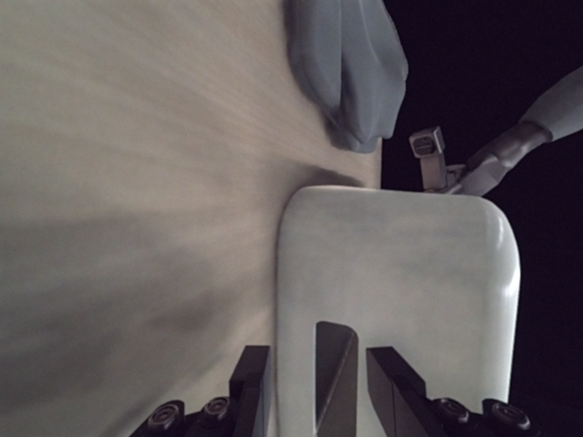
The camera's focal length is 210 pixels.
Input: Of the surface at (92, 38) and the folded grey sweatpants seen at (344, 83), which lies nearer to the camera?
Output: the surface at (92, 38)
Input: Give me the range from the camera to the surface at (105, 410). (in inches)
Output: 1.9 inches
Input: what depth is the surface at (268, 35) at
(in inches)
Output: 3.9 inches
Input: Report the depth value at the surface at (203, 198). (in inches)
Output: 2.7 inches
